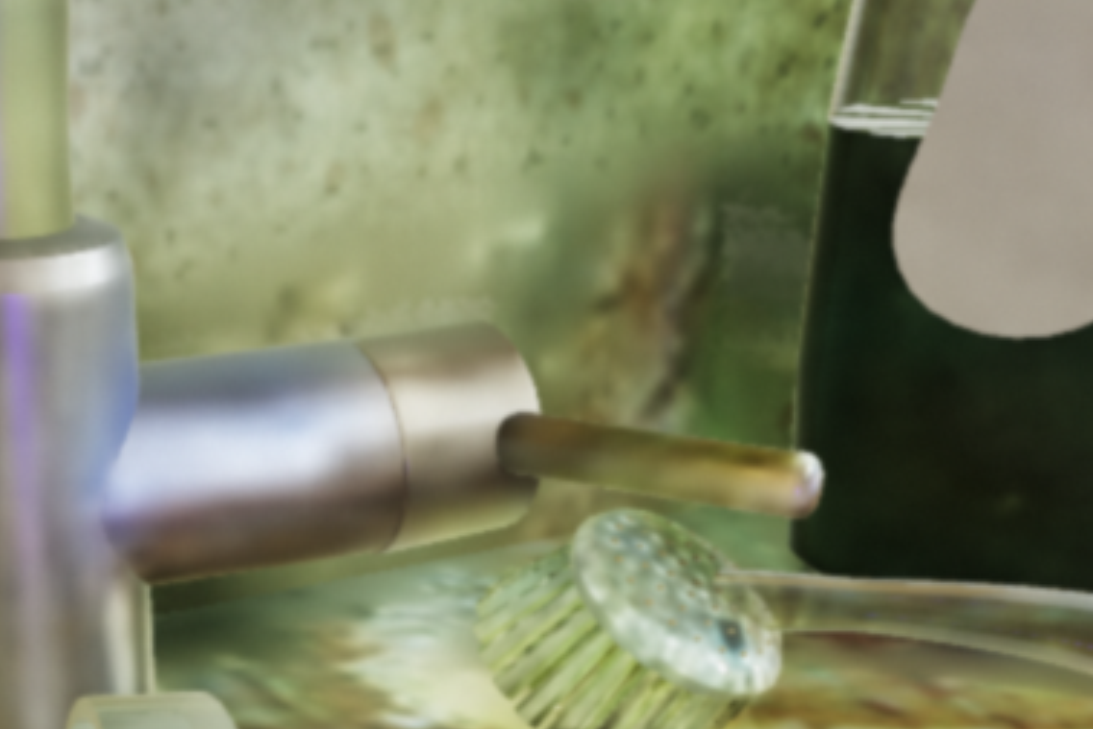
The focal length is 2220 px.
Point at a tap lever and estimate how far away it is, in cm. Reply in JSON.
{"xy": [627, 471], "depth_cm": 37.2}
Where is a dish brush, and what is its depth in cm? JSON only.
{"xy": [693, 661], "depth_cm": 41.5}
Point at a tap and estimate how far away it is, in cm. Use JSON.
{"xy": [347, 439], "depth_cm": 37.1}
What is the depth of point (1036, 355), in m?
0.46
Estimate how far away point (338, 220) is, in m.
0.48
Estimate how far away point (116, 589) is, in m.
0.36
